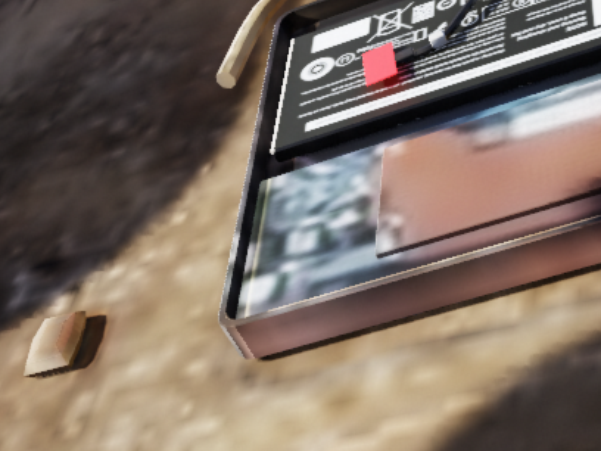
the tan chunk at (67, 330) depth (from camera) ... 61.5 cm
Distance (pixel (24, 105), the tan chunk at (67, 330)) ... 22.5 cm
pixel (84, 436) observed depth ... 57.1 cm
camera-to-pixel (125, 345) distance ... 60.3 cm
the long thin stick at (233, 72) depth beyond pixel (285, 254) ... 12.3 cm
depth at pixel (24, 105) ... 80.7 cm
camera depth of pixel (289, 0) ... 76.5 cm
